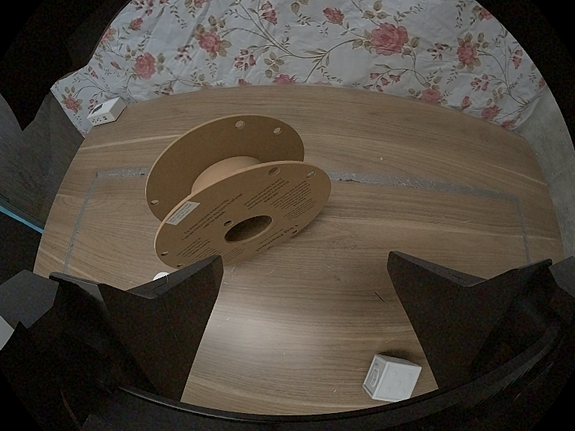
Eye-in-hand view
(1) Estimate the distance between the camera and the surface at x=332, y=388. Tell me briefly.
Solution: 0.242 m or so.
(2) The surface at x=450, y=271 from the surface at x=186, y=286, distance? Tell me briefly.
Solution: Estimated: 0.100 m.
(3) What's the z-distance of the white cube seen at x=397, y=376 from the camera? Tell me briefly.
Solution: Close to 0.200 m.
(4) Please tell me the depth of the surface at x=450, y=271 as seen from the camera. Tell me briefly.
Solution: The camera is 0.069 m from the surface at x=450, y=271.
